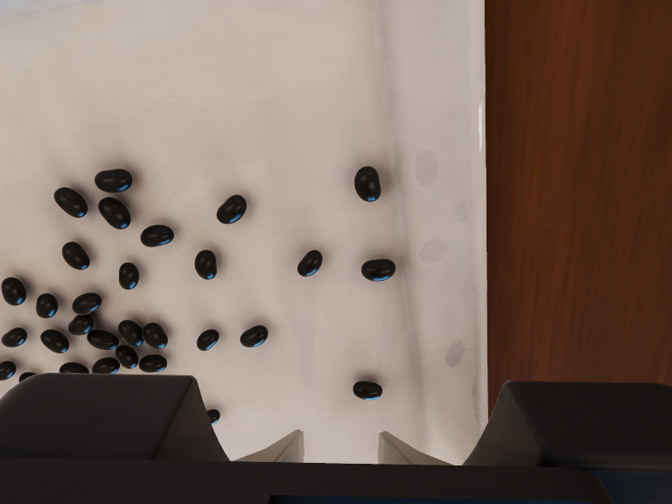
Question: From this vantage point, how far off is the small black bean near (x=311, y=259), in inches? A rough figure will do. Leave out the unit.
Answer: 5

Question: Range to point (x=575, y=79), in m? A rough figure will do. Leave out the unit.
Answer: 0.11

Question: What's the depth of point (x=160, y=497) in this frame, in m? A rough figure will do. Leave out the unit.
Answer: 0.04

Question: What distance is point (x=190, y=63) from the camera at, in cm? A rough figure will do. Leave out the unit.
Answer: 11

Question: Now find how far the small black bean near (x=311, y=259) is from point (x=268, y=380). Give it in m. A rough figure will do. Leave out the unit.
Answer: 0.06

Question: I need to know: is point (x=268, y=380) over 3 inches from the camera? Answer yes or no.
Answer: yes

